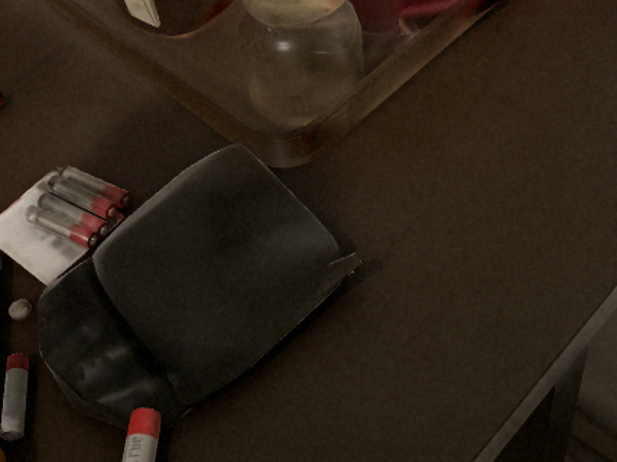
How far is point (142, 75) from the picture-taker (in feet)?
1.835

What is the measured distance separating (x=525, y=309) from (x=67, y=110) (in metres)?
0.325

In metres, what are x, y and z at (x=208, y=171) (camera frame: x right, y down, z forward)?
(-0.054, -0.033, 0.452)

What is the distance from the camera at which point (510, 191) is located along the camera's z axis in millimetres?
448

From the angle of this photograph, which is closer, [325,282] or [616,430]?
[325,282]

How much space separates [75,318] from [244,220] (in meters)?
0.097

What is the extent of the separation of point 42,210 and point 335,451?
0.217m

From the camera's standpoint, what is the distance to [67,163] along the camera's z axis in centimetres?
51.6

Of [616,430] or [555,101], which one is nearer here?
[555,101]

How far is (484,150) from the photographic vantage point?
46.9cm

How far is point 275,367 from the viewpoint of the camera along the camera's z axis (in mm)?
402

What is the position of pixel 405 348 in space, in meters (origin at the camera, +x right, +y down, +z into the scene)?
(0.047, 0.057, 0.397)

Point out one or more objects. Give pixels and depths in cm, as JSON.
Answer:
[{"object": "black pouch", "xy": [237, 253], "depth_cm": 40.8}]

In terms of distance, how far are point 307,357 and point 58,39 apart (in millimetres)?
333

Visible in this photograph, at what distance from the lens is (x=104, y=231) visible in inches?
18.26

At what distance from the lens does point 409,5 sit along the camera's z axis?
1.693 ft

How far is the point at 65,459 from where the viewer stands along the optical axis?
1.273 ft
